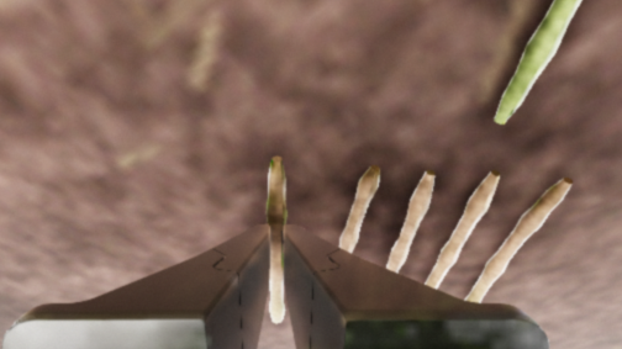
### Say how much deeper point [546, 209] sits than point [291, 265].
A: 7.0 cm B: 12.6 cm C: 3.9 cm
C

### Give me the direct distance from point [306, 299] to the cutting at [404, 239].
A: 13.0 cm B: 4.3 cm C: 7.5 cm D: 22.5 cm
C

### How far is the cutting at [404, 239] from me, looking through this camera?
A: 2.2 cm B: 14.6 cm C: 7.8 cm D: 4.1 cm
B

